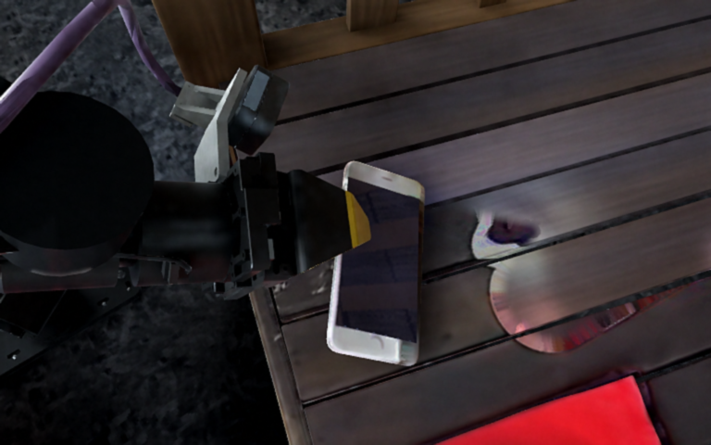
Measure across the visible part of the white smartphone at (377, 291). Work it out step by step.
Actual size ≈ 13.0 cm
Edge pixels: (371, 359), (390, 172)
Size in pixels = √((390 - 371)² + (359 - 172)²) = 188 px
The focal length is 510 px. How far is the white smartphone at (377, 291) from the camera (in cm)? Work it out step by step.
Distance from the camera = focal length × actual size / size in pixels = 510 × 13.0 / 188 = 35.3 cm
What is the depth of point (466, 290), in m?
0.365
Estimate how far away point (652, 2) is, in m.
0.475
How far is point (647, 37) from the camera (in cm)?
45.9
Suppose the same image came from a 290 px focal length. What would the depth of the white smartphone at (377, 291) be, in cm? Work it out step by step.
Distance from the camera = focal length × actual size / size in pixels = 290 × 13.0 / 188 = 20.1 cm
